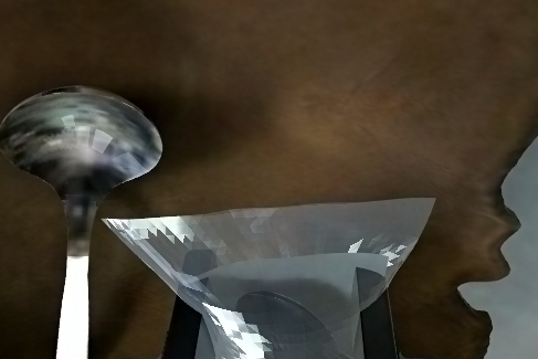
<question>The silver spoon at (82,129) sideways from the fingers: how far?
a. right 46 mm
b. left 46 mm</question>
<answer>b.</answer>
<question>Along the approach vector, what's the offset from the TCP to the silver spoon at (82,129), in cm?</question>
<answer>1.4 cm.</answer>
